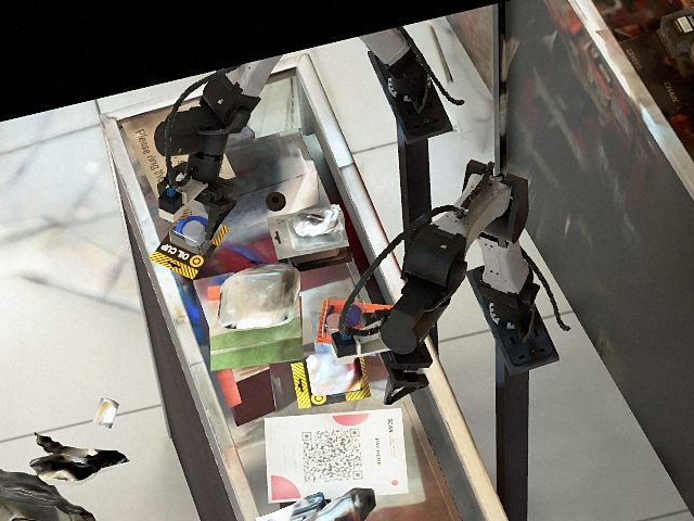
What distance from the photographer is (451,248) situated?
3802 millimetres

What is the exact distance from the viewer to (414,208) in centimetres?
491.5

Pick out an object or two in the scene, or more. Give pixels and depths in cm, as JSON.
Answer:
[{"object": "oil cup pack", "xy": [184, 238], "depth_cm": 447.5}, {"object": "yellow black blister pack", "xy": [324, 375], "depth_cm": 429.1}, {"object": "white qr code sheet", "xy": [344, 464], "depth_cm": 424.7}]

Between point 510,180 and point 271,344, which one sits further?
point 271,344

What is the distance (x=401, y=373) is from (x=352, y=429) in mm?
413

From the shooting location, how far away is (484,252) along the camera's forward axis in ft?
13.536

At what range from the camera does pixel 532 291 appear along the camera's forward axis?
4253 millimetres

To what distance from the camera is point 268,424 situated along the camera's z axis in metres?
4.295

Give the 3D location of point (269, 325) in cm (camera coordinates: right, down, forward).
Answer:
(-12.5, 10.4, 429.8)

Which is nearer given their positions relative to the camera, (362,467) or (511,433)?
(362,467)

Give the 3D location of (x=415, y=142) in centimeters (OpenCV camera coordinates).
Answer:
(12.2, -20.9, 475.2)

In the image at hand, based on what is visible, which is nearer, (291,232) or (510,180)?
(510,180)

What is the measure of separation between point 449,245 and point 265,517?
2.027 feet

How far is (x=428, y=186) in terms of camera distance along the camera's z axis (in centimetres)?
487.2

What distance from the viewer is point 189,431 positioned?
16.194ft

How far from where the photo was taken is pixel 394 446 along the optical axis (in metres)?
4.260

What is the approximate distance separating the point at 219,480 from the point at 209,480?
0.791 feet

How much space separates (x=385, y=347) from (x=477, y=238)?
0.292m
